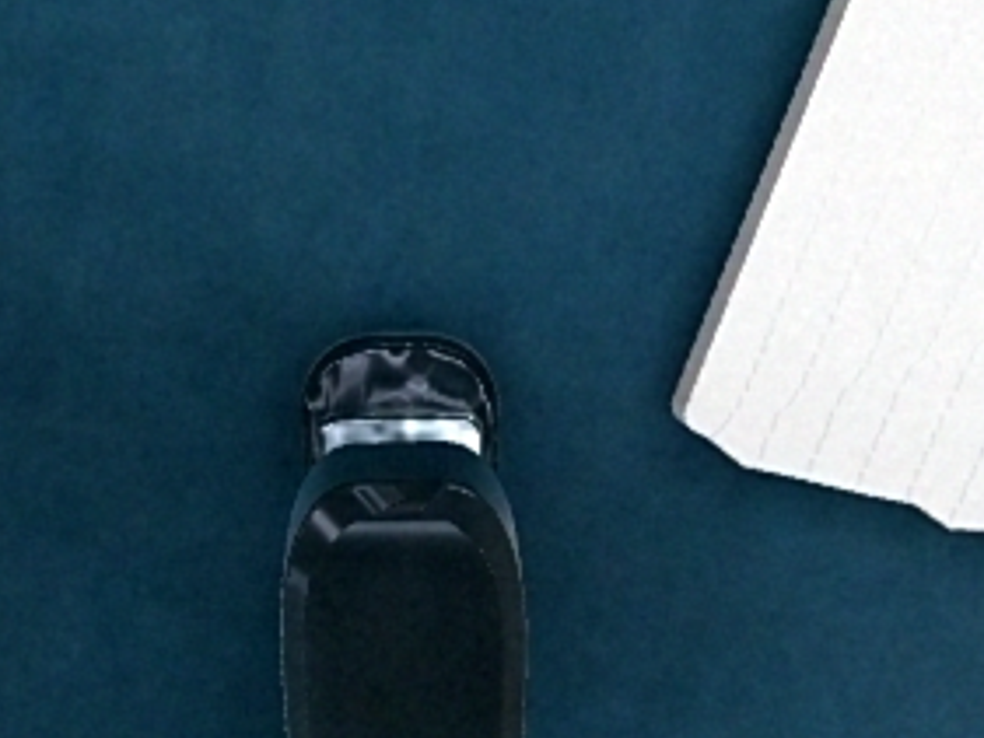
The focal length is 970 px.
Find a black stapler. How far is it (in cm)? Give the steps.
Location: (379, 575)
Endpoints: (288, 722), (525, 722)
Size in pixels = 525 − 288 = 237 px
Physical size ≈ 2.8 cm
Distance = focal length × physical size / size in pixels = 970 × 2.8 / 237 = 11.5 cm
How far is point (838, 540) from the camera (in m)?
0.164
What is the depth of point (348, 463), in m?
0.110
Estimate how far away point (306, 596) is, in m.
0.106
